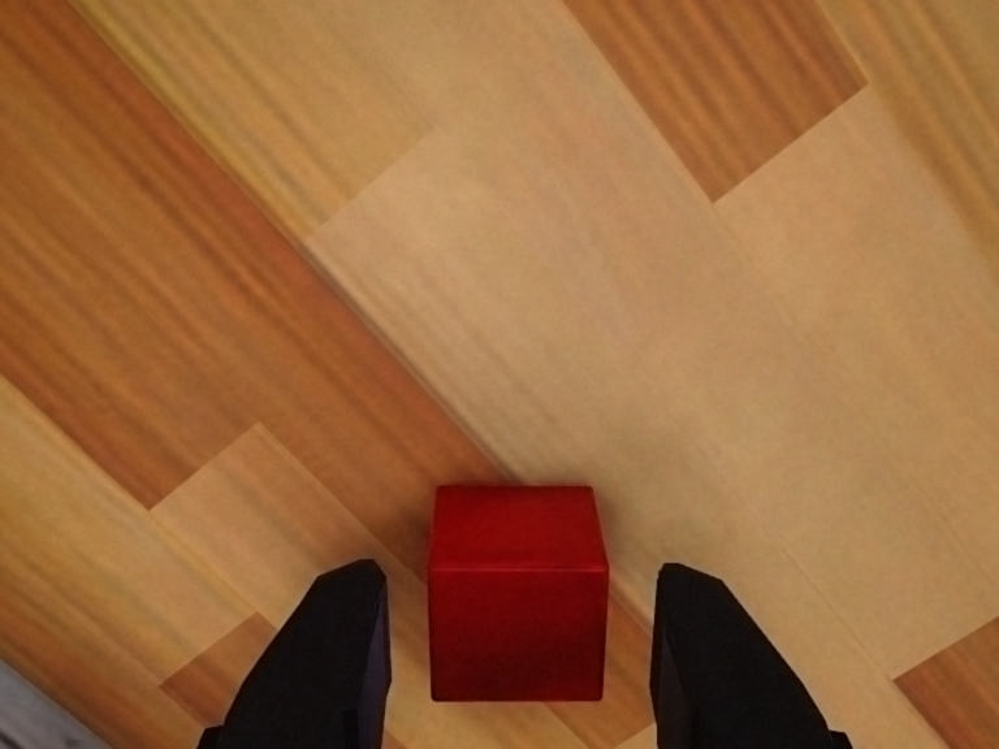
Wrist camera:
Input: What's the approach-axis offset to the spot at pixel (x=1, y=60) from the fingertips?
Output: 2.4 cm
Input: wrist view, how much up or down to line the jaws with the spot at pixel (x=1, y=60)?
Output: 9.2 cm up
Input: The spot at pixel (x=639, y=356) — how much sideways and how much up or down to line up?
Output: 2.2 cm to the right, 4.0 cm up
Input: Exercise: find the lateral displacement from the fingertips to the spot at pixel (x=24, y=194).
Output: 8.5 cm to the left
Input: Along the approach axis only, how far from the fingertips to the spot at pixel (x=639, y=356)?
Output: 2.4 cm
